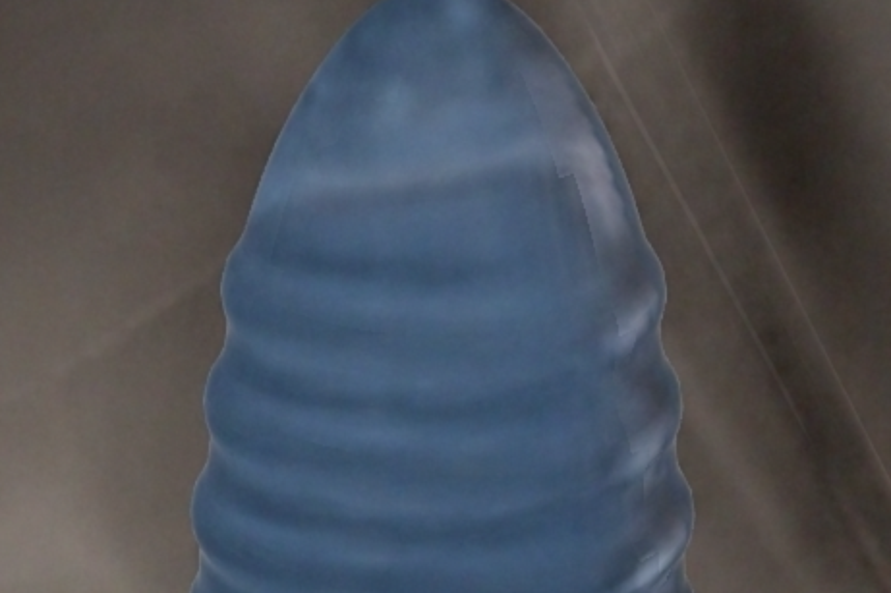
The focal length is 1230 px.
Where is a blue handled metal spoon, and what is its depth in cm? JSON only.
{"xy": [387, 377], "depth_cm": 4.7}
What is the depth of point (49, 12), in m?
0.081
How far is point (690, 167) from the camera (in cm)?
9.3
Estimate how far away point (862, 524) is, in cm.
11.8
